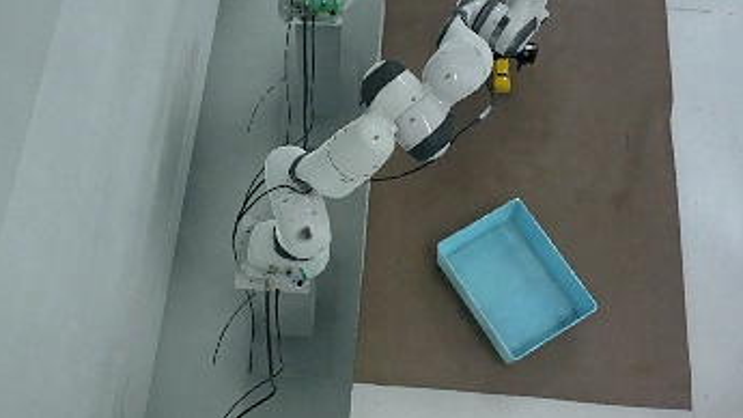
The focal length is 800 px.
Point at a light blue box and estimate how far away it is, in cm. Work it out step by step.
Pixel: (496, 272)
Endpoints: (475, 222), (553, 336)
Size in the image = sqrt((553 - 475)**2 + (336 - 222)**2) = 138 px
Real size ~ 32.7 cm
Depth = focal length * real size / size in the image = 800 * 32.7 / 138 = 189.6 cm
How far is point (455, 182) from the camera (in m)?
2.038
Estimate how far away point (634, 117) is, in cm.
213.0
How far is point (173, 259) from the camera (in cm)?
271.7
